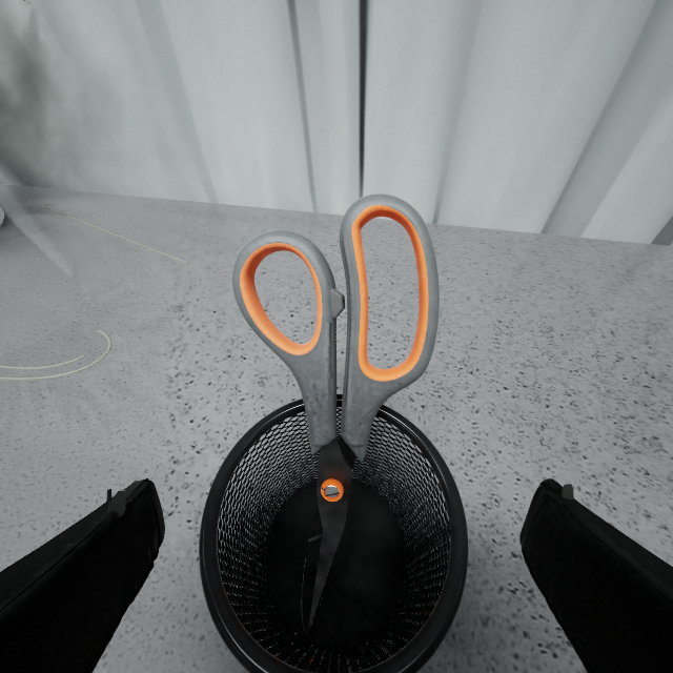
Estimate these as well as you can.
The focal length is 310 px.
- What's the depth to the black mesh container at pixel 362,629, in cm? Round it. Number only.
= 15
- What's the depth to the spot at 258,22, in cm? Round it. Number only.
= 35
- What's the depth to the spot at 140,671, in cm? Round it. Number only.
= 15
- What's the depth to the spot at 666,395, in cm? Round it. Number only.
= 25
- What's the depth to the spot at 442,386, in cm? Round it. Number only.
= 26
